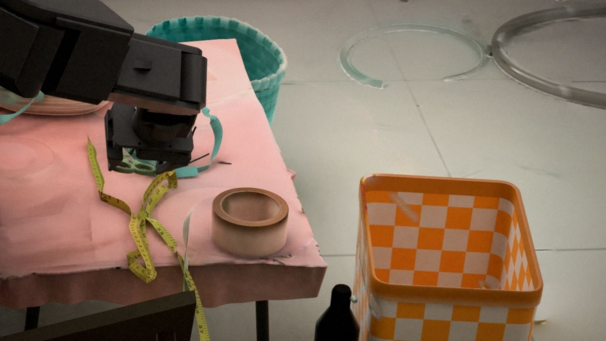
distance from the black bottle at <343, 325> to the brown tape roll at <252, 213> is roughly 0.2 m
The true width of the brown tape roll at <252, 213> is 0.1 m.
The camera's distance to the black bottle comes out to 2.7 m.
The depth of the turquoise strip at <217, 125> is 2.9 m.
